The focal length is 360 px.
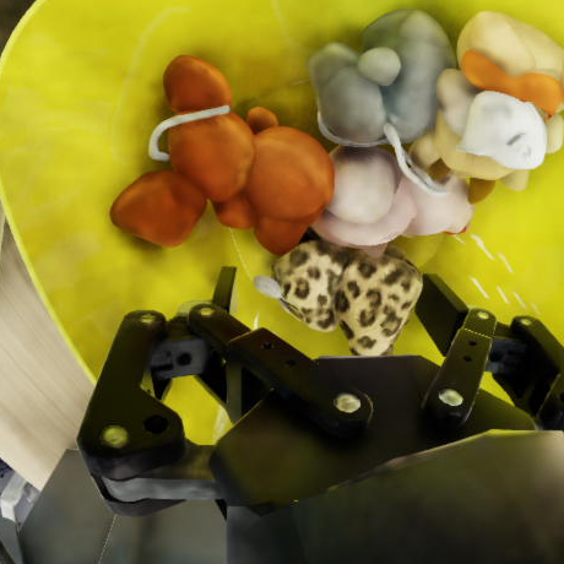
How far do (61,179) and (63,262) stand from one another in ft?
0.088

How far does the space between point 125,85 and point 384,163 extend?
10.0 cm

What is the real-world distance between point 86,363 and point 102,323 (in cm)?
1.6

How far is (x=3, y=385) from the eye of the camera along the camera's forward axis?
0.228 meters

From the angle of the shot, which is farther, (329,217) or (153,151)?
(329,217)

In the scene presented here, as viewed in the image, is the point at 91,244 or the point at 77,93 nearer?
the point at 77,93

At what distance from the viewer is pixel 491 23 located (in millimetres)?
73

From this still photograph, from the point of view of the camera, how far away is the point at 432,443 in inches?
2.83

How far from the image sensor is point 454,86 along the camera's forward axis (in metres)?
0.092

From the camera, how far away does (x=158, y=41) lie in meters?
0.095

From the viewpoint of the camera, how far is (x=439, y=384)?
0.081m

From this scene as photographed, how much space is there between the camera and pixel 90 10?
0.068m

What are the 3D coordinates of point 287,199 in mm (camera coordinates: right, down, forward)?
(2, -29, 125)

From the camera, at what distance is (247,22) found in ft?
0.330

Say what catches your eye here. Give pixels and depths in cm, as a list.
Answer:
- pale pink plush animal [405,199]: 12.9 cm
- plush leopard [359,302]: 14.1 cm
- grey plush koala [394,61]: 9.4 cm

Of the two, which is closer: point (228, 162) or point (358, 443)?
point (358, 443)

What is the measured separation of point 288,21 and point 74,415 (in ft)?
0.951

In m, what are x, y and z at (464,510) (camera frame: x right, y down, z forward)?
(0.022, 0.027, 0.034)
